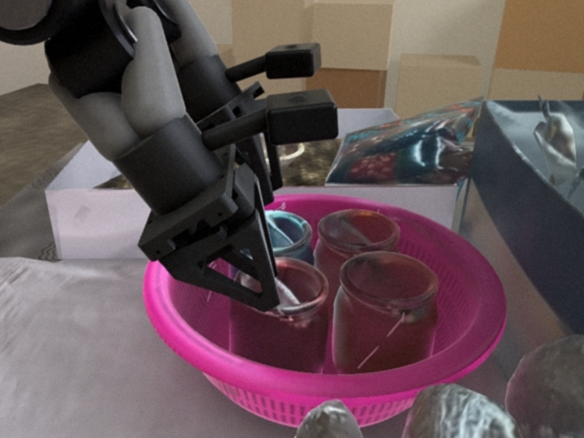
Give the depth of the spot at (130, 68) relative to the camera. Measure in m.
Looks like 0.309 m.

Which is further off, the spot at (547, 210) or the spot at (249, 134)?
My answer is the spot at (547, 210).

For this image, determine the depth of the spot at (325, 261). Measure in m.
Approximately 0.501 m.

